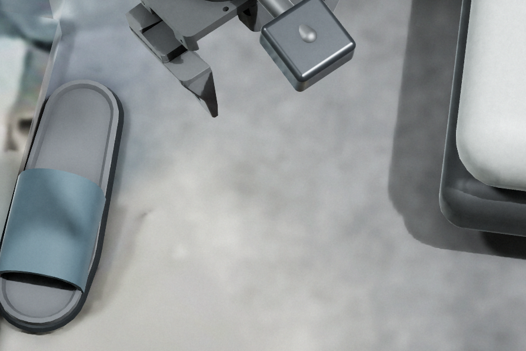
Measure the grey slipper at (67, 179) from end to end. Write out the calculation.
True size ≈ 23.8 cm
Edge pixels: (31, 331), (91, 80)
Size in pixels = √((91 - 31)² + (331 - 80)²) = 258 px
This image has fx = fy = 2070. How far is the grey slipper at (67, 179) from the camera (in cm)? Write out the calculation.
Depth = focal length × true size / size in pixels = 2070 × 23.8 / 258 = 191.0 cm
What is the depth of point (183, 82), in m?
1.252
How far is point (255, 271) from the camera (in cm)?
178.8
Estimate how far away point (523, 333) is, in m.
1.753
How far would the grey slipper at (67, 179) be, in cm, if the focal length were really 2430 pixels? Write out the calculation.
Depth = focal length × true size / size in pixels = 2430 × 23.8 / 258 = 224.2 cm
